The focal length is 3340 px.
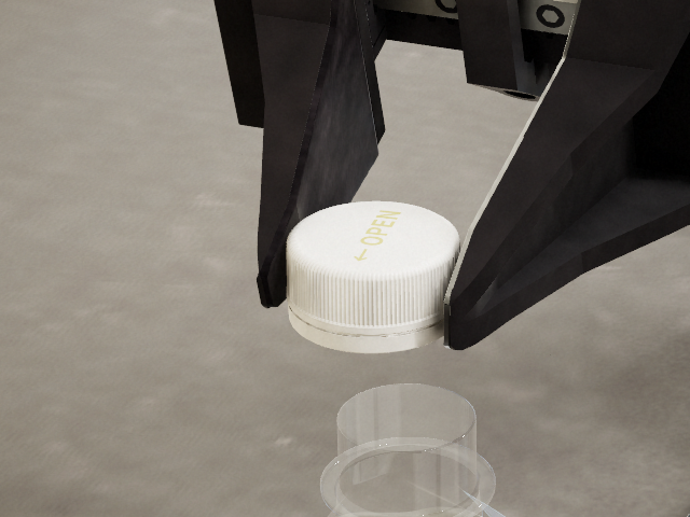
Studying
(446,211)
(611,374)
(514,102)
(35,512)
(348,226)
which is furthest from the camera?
(514,102)

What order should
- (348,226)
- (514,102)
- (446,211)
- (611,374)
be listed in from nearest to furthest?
(348,226) → (611,374) → (446,211) → (514,102)

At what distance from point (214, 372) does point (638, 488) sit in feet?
0.476

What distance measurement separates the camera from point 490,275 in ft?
1.857

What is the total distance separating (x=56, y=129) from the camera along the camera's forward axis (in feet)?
3.892

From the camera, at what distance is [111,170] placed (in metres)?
1.155

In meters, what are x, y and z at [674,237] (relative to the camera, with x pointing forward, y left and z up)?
(1.100, -0.108, 0.007)

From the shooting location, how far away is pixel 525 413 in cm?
100.0

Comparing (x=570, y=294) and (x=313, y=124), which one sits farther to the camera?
(x=570, y=294)

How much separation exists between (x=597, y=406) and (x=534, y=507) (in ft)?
0.200

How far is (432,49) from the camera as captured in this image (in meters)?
1.241

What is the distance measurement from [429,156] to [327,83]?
0.564m

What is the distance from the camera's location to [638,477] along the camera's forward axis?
0.965 m

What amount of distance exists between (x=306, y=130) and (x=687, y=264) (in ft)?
1.670

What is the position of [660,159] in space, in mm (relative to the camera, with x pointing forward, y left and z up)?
(619, -58, 18)

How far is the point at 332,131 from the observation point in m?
0.602

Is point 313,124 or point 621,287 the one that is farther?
point 621,287

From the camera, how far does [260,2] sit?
606mm

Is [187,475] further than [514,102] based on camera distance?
No

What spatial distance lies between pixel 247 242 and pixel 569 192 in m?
0.514

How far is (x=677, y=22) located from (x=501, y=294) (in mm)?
57

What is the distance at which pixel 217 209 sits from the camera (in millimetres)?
1127

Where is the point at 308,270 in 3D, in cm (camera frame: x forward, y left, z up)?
(56.7, 0.6, -0.2)
